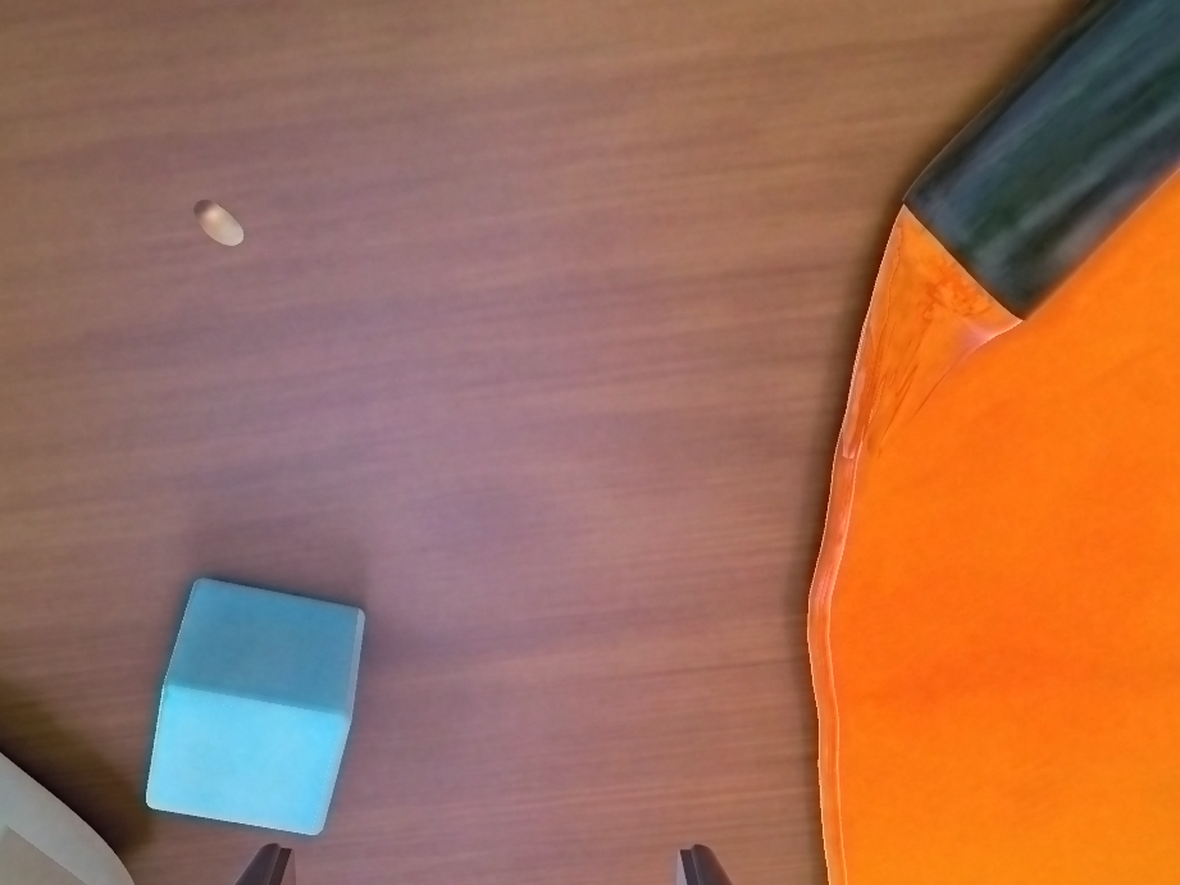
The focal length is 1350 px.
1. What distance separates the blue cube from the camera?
17.7 centimeters.
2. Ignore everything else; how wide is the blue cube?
2.4 centimeters.
